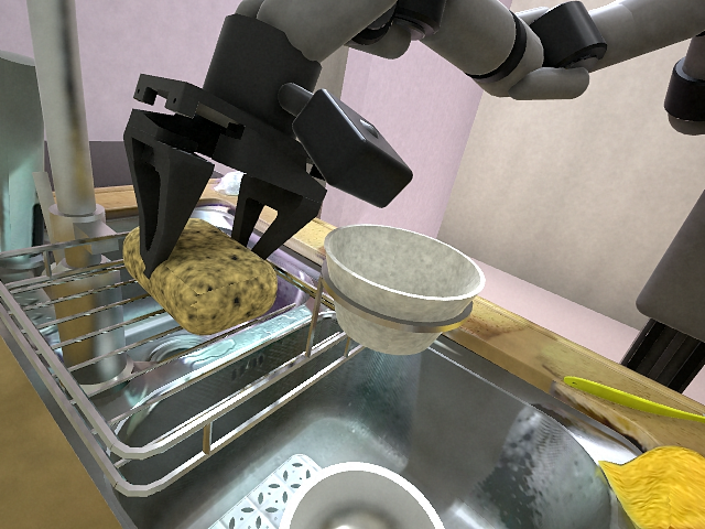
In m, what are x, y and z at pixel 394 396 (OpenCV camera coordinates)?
(0.059, 0.182, 0.520)

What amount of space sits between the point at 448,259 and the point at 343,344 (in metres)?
0.37

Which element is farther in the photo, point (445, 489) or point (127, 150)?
point (445, 489)

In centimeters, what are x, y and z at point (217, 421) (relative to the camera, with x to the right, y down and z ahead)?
(-14.8, 17.2, 41.3)

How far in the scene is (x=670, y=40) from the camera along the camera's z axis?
0.45m

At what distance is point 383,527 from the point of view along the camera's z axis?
42.3cm

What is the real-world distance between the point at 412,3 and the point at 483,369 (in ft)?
1.26

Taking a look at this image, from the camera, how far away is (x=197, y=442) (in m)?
0.40

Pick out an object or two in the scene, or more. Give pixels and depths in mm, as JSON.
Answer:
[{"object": "round dish", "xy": [424, 269], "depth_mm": 196}, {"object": "metallic sink tap", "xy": [65, 99], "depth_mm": 225}, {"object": "wire sink caddy", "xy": [234, 399], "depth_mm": 151}, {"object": "yellow toothbrush", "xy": [587, 388], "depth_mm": 397}, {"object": "speckled yellow sponge", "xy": [204, 303], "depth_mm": 188}]

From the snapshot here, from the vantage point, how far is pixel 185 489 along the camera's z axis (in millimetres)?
408

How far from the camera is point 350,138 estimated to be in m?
0.14

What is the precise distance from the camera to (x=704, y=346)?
653 mm

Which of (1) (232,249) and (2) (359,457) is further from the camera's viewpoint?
(2) (359,457)

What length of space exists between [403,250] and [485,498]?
0.42m

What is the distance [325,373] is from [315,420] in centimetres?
38.9

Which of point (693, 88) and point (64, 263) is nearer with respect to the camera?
point (64, 263)

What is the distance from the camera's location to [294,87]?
0.627 ft

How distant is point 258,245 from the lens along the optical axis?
0.796 ft
